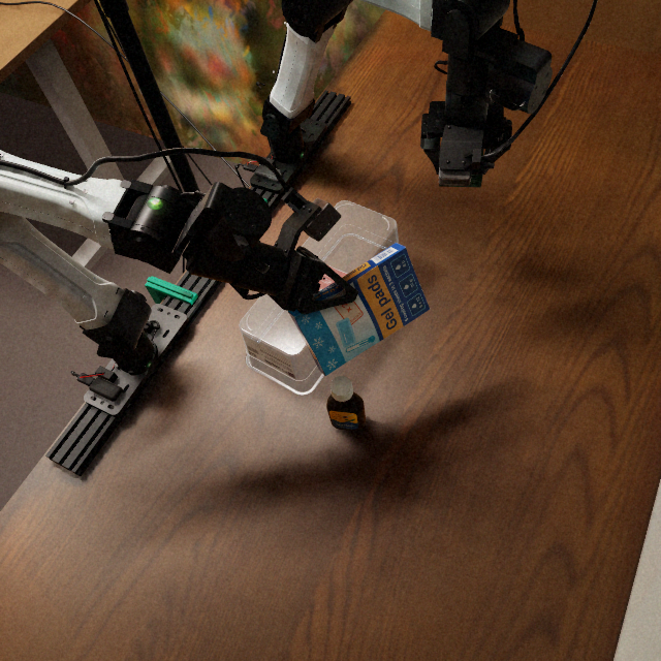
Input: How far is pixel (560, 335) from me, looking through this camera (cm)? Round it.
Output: approx. 98cm
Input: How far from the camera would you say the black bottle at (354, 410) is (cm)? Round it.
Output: approx. 87cm
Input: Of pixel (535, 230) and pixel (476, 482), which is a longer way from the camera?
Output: pixel (535, 230)
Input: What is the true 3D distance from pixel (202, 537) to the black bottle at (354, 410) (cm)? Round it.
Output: approx. 27cm
